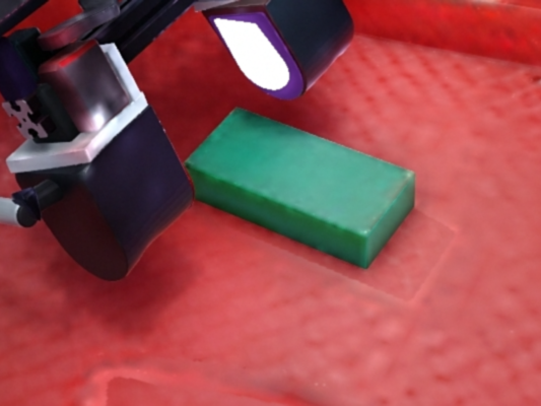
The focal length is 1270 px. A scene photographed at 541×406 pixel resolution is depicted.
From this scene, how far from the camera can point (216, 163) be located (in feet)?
1.201

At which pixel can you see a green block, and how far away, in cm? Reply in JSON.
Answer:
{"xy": [252, 173], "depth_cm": 36.2}

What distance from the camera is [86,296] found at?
354mm

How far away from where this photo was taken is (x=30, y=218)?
0.966 feet

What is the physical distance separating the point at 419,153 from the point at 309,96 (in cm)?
4.4

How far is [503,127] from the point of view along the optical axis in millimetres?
387

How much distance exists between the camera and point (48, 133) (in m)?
0.298

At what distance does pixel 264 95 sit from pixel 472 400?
0.133 m

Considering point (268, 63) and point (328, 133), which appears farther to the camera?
point (328, 133)

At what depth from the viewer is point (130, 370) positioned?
33.5 centimetres

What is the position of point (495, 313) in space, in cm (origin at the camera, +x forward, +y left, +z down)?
(33.7, -6.0, 2.9)

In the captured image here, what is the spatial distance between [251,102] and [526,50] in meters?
0.090

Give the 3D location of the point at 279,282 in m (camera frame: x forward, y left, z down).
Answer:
(0.351, -0.003, 0.022)

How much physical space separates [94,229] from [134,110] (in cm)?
3.0

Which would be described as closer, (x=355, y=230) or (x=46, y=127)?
(x=46, y=127)

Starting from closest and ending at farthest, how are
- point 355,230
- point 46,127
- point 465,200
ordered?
point 46,127, point 355,230, point 465,200

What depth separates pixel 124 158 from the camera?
30.3 centimetres

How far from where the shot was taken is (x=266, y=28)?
13.37 inches
